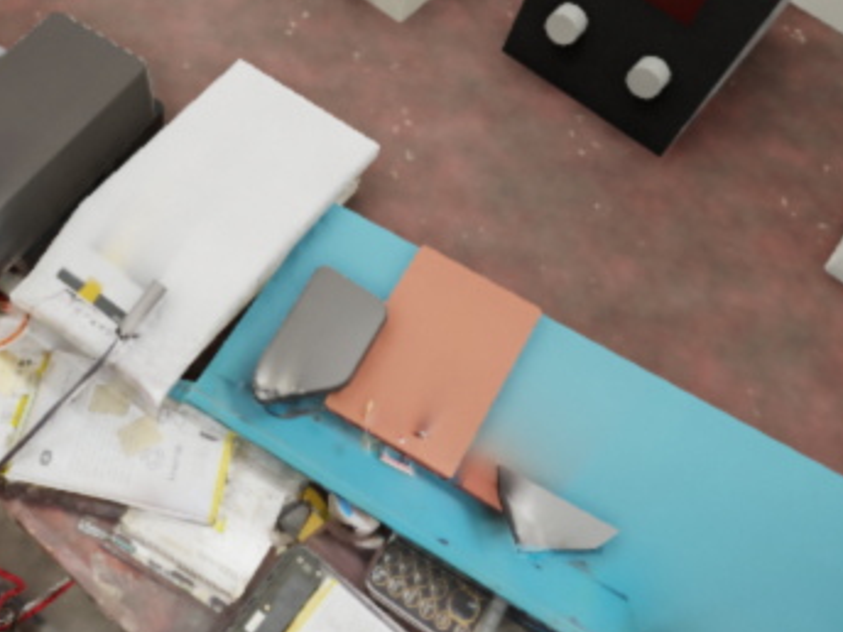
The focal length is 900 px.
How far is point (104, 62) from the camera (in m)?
0.460
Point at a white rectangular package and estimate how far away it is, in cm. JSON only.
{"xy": [192, 211], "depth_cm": 43.8}
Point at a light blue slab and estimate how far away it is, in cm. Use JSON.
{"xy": [753, 535], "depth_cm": 39.3}
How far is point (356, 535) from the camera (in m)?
0.408
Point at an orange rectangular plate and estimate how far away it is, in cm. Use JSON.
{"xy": [476, 327], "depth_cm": 42.7}
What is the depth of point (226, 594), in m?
0.392
